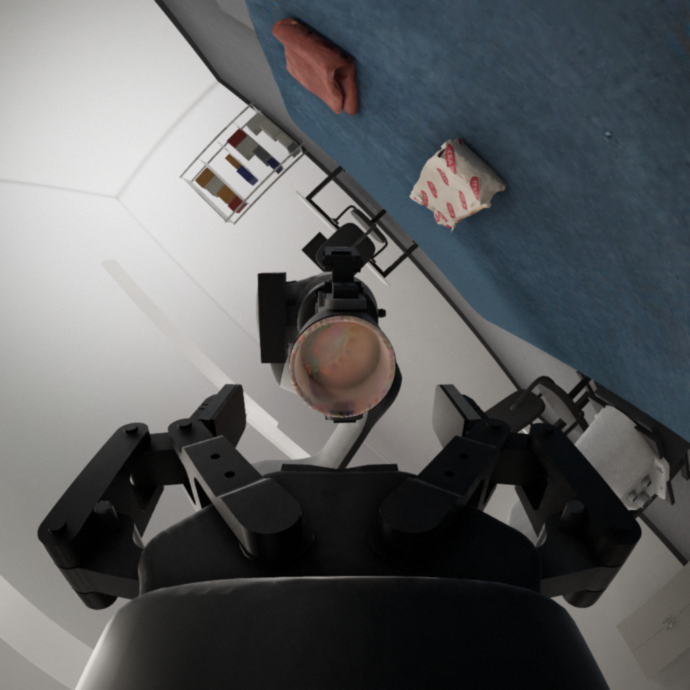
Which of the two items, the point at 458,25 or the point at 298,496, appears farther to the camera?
the point at 458,25

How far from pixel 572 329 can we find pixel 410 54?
14.07 inches

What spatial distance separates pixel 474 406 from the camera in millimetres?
128

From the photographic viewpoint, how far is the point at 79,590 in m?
0.046

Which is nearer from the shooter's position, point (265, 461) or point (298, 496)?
point (298, 496)

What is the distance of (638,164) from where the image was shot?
0.369 feet

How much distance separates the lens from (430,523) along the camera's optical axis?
2.07 inches

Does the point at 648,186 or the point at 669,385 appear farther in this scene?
the point at 669,385

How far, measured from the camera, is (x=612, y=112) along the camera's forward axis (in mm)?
102

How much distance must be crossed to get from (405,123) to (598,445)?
1.615 ft

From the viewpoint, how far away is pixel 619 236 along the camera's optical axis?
171 millimetres

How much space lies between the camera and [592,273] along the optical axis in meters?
0.237

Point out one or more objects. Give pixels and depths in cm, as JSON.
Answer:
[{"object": "folded cloth", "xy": [317, 77], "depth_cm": 31.0}, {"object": "cup", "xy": [324, 373], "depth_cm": 21.7}]

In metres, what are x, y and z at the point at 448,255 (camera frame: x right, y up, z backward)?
(0.205, 0.178, -0.632)

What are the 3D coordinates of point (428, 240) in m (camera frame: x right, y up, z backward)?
(0.176, 0.220, -0.678)

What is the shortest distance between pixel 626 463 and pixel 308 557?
49.9cm

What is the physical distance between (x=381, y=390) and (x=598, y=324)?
27.4 centimetres

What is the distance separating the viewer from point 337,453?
1.498 ft
